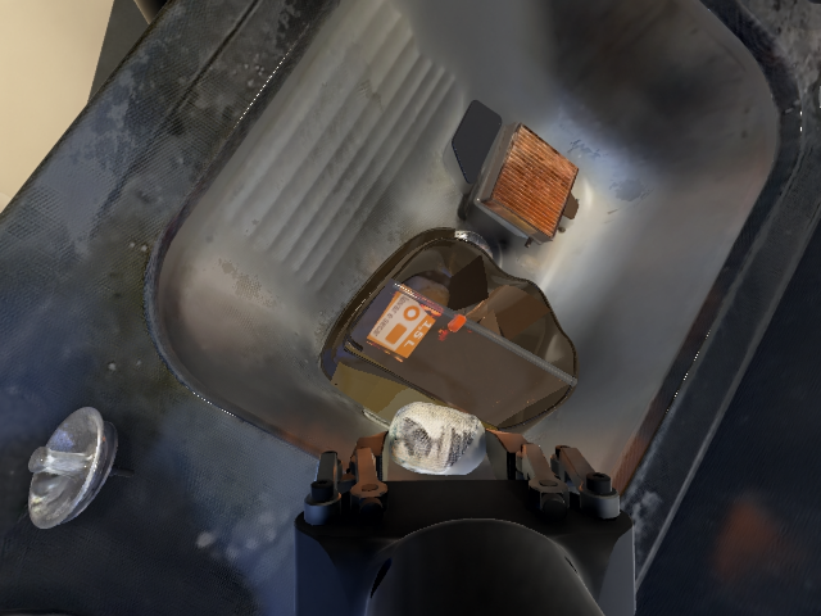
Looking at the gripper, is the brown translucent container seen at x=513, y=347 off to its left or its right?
right
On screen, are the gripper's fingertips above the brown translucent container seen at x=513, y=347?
no
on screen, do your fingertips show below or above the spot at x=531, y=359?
below
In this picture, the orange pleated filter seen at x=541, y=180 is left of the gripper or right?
right
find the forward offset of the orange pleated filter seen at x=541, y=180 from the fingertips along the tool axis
25.8 centimetres
